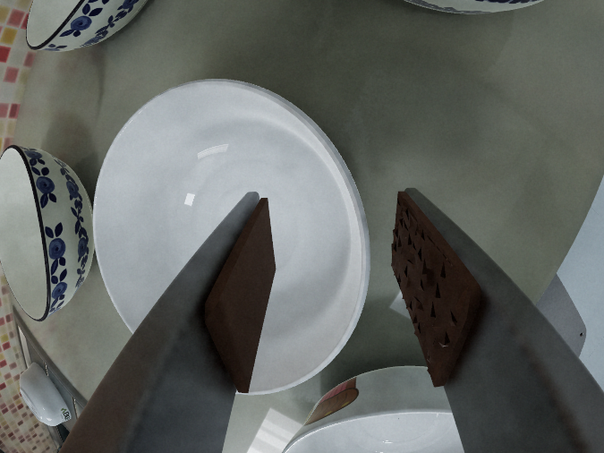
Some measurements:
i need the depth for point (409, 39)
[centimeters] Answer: 13.2 centimeters
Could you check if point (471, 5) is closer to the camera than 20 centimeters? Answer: yes
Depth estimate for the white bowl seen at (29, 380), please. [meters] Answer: 0.323 meters
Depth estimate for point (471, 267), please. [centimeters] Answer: 4.1 centimeters
